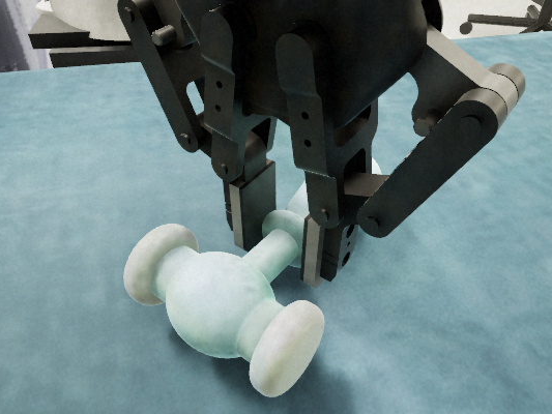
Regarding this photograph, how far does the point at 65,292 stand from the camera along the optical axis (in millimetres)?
219

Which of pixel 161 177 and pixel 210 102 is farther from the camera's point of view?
pixel 161 177

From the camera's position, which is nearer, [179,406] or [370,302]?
[179,406]

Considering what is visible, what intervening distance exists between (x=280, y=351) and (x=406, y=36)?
0.097m

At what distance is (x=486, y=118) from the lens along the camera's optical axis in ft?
0.372

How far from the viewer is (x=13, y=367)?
0.626 ft

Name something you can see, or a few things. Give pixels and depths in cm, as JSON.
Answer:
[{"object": "toy hammer", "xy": [282, 337], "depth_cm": 15.1}]

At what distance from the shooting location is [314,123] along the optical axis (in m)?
0.139

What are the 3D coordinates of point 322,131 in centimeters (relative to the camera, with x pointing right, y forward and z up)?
(1.3, 13.9, 2.1)

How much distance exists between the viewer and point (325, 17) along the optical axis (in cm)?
12.5

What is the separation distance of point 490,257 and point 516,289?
0.068 ft

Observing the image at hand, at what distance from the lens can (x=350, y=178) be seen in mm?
169

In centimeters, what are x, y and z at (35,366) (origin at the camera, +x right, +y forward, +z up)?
(-9.4, 19.1, -6.3)

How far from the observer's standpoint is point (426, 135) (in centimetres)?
12.5

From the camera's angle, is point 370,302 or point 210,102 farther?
point 370,302

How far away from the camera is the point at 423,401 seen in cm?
18.2

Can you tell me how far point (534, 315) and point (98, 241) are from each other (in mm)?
206

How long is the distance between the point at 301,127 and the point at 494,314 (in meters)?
0.131
